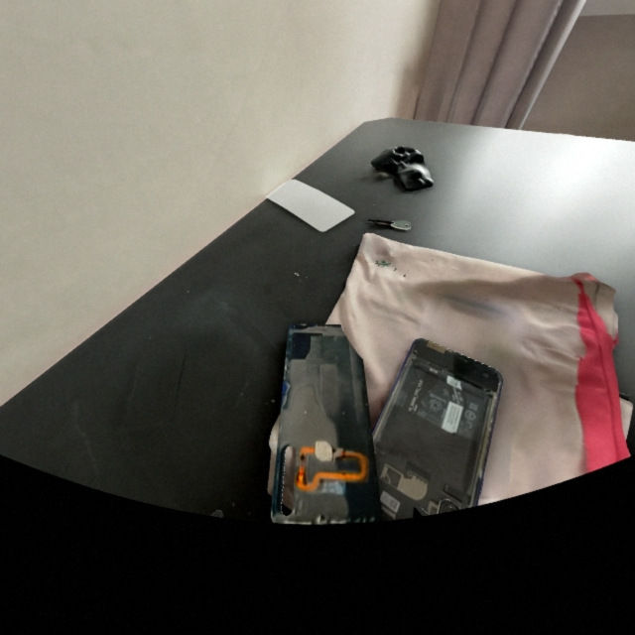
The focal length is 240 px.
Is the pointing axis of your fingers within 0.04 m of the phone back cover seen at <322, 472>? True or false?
True.
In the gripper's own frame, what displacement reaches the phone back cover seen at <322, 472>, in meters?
0.004 m right, 0.019 m down, 0.054 m forward.
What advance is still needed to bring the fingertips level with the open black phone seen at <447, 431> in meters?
0.070 m.
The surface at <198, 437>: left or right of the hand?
Left.
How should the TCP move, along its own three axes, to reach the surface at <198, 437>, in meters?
0.098 m left, 0.015 m down, 0.089 m forward.
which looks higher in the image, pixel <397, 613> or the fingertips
The fingertips.
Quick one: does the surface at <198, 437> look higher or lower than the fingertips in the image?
Higher.
